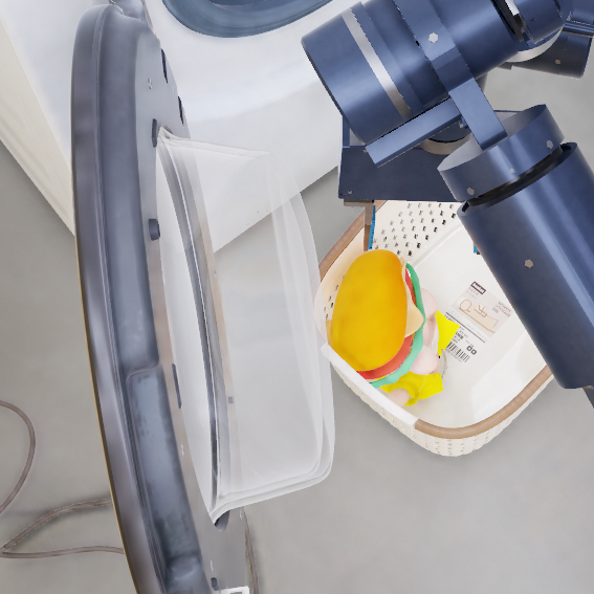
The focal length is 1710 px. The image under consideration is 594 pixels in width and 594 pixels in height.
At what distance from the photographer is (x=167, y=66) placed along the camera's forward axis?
4.320 feet

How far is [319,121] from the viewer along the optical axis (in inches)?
65.82

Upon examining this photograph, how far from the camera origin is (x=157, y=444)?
1.057 meters

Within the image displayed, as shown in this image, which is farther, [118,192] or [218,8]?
[218,8]

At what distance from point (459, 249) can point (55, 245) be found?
427mm

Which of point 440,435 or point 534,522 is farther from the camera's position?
point 534,522

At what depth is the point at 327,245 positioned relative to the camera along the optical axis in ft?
5.867

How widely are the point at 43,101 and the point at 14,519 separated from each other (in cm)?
53.1

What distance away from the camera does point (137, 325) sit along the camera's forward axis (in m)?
1.034

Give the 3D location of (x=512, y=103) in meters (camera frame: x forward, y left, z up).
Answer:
(1.832, -0.231, 0.207)

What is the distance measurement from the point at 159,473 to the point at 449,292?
0.733m

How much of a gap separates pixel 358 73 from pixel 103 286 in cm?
20.2

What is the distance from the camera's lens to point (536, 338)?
101.7 centimetres

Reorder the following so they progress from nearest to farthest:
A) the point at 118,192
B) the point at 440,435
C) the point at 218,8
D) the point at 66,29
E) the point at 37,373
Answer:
the point at 118,192, the point at 66,29, the point at 218,8, the point at 440,435, the point at 37,373

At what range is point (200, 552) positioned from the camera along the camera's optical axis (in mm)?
1107

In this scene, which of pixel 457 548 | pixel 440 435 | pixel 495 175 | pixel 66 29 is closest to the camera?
pixel 495 175

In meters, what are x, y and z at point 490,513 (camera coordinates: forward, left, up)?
(1.667, -0.189, -0.211)

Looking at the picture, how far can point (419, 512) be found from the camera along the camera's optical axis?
167.3 centimetres

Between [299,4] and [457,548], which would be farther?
[457,548]

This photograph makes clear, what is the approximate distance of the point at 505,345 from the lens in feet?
5.643

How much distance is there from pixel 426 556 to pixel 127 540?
25.60 inches

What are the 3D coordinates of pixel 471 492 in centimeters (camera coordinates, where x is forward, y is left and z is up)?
(167.6, -17.1, -19.2)

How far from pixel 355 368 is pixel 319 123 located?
253 mm
